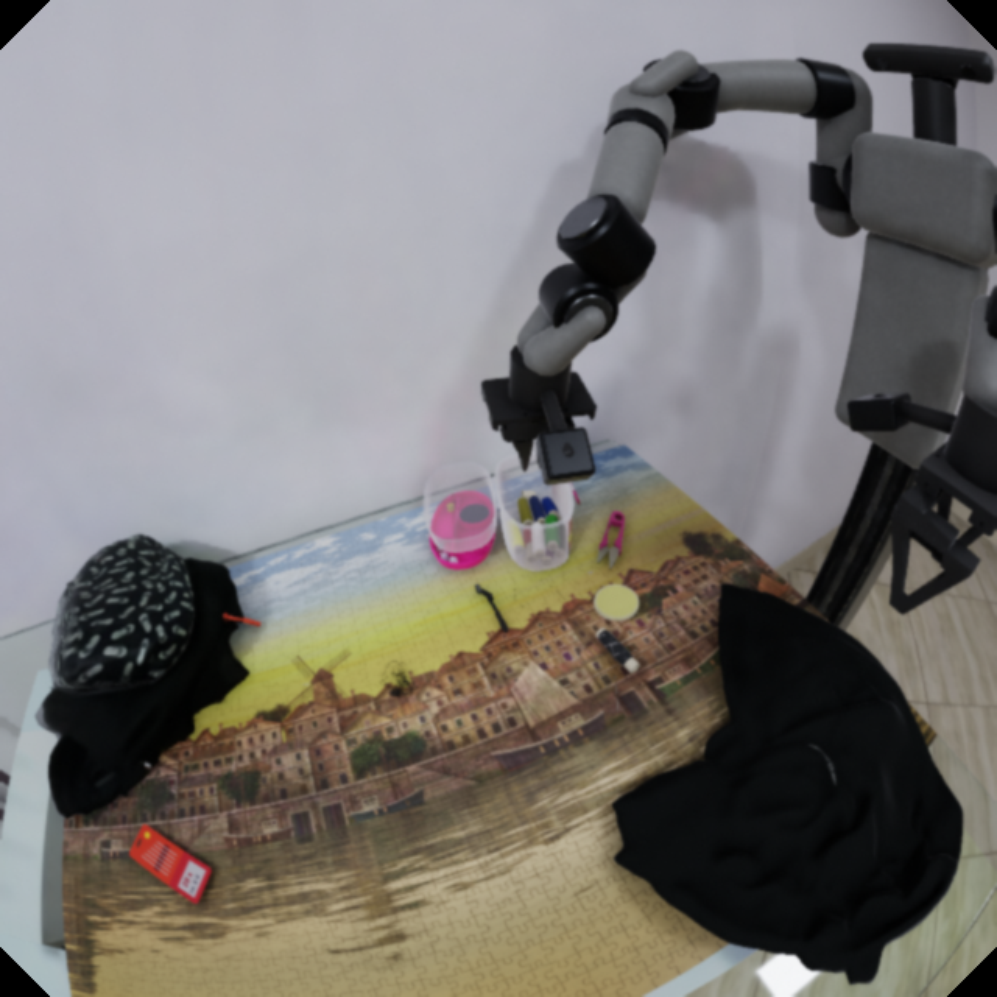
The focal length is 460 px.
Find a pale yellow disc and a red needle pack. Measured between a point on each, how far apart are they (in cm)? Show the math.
Pale yellow disc: at (617, 600), depth ≈ 45.6 cm
Red needle pack: at (164, 859), depth ≈ 23.5 cm
Offset in the image plane ≈ 45.9 cm
Depth offset = 45.6 − 23.5 = 22.1 cm
Straight-line distance = √(offset in the image plane² + depth offset²) = √(45.9² + 22.1²) = 50.9 cm
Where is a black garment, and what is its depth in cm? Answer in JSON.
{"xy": [88, 748], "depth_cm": 27.9}
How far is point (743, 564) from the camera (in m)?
0.48
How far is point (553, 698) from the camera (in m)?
0.38
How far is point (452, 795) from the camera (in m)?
0.31
